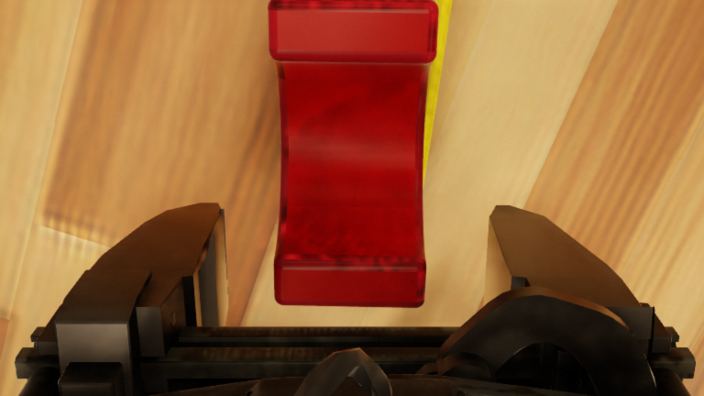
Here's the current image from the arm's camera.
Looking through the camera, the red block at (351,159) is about 17.0 cm away.
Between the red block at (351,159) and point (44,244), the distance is 9.9 cm.
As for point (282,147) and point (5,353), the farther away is point (5,353).
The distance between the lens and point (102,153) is 21.2 cm.
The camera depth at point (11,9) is 20.0 cm.
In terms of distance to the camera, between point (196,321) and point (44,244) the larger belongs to point (44,244).
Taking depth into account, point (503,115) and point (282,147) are 6.5 cm apart.
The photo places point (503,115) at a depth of 20.8 cm.
